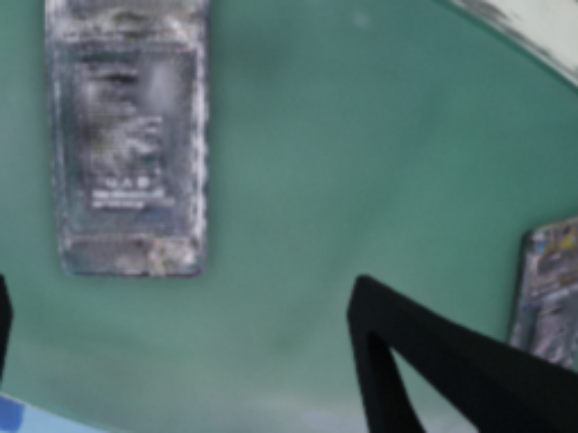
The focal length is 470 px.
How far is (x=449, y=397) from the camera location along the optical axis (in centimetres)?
7.7

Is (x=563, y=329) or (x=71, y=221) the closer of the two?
(x=71, y=221)

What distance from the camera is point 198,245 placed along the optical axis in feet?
0.751

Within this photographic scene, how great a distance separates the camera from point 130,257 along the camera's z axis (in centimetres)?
22.2

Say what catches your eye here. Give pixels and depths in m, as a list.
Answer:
- disassembled phone (545, 325): 0.301 m

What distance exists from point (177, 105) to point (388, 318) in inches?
5.56

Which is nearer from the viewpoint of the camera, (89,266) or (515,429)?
(515,429)

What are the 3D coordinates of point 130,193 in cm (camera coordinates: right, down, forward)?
(-7.3, -1.0, 21.1)

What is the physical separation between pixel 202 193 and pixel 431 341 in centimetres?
15.6

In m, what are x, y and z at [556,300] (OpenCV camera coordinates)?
(0.188, 0.061, 0.295)

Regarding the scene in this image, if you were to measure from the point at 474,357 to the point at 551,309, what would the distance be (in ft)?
0.899

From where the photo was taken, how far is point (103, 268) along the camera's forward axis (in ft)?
0.727

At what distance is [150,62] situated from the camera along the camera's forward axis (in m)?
0.192

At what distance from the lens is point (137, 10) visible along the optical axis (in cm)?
18.4

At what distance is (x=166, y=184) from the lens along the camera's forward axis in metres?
0.213

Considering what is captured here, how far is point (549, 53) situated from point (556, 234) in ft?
0.363

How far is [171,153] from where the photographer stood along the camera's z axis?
0.208m

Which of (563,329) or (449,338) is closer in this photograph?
(449,338)
